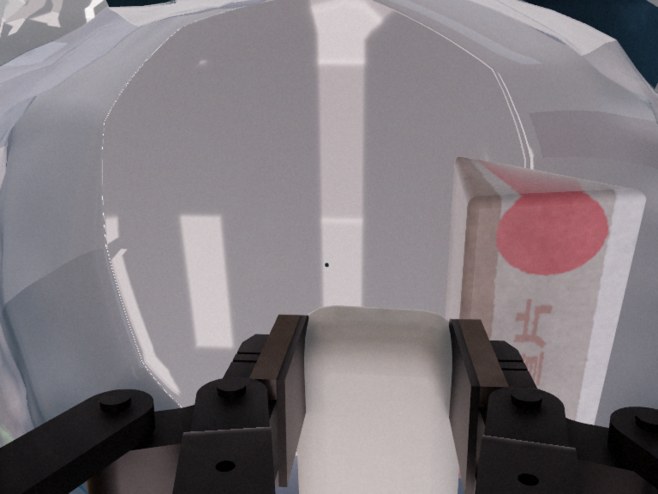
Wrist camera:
Prompt: Please tell me the depth of the surface at (x=470, y=397) as seen from the camera.
1) 0.119 metres 2) 0.461 metres 3) 0.234 metres
Response: 1)

Prompt: How far is the surface at (x=314, y=485) away from the surface at (x=470, y=397)?
1) 0.145 metres 2) 0.060 metres 3) 0.093 metres
Response: 2)

Prompt: How far is the surface at (x=283, y=339) away from the surface at (x=404, y=405)?
1) 0.021 metres 2) 0.033 metres
Response: 2)

